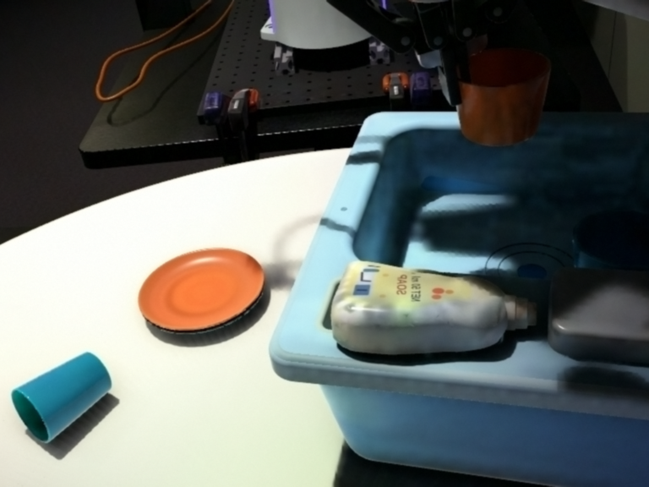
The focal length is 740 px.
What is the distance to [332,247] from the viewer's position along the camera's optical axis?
1.427ft

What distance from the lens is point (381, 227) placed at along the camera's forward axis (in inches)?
20.15

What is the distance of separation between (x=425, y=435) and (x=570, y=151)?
0.806 ft

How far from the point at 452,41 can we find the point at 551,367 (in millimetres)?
196

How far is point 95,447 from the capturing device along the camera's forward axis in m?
0.461

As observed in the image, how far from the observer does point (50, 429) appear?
45.1 cm

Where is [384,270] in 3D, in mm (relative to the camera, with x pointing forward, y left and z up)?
(383, -31, -14)

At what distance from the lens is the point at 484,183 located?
1.834 ft

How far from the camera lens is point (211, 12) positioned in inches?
49.68

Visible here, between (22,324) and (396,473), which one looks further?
(22,324)

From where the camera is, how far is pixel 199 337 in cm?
53.5

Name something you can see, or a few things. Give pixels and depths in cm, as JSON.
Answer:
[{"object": "blue cup", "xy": [61, 405], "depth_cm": 45.6}, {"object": "orange saucer", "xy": [199, 278], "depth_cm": 57.9}, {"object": "orange mug", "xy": [497, 79], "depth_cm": 47.7}]

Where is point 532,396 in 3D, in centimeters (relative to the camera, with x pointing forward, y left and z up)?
(33.7, -9.3, -6.8)

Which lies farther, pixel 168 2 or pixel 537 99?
pixel 168 2

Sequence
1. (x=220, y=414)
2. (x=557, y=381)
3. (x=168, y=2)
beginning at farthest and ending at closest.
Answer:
(x=168, y=2) > (x=220, y=414) > (x=557, y=381)

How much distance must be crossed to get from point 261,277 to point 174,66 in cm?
61.9

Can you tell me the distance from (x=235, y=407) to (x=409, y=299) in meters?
0.175

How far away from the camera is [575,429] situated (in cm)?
35.4
